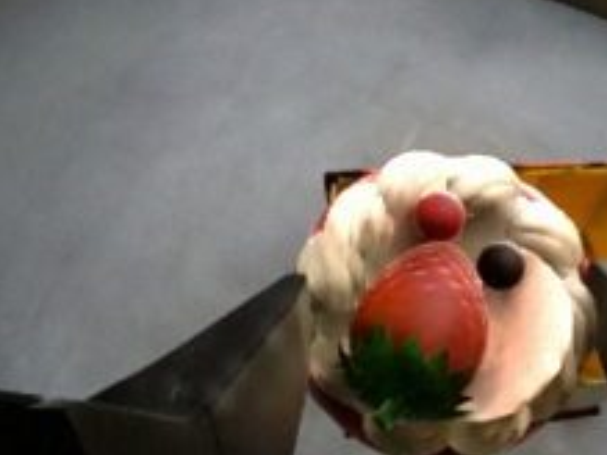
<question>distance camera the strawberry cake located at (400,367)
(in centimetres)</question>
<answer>7.8cm.</answer>
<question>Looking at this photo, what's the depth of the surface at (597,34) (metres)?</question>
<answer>0.387m.</answer>
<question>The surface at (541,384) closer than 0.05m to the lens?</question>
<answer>No.</answer>
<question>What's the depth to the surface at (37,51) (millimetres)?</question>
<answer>449mm.</answer>
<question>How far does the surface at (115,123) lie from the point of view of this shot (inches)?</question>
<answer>15.8in.</answer>
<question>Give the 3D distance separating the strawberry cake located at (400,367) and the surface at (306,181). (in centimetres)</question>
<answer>28.6cm.</answer>
